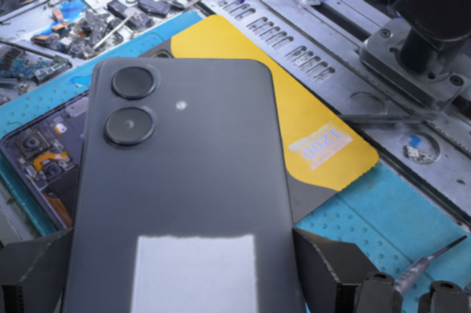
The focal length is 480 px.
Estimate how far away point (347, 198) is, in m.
0.275
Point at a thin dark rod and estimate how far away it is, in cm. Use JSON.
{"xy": [410, 119], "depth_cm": 29.8}
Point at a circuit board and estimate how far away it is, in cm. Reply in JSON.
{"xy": [44, 68], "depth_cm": 33.4}
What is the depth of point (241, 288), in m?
0.155
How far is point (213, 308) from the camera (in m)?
0.151
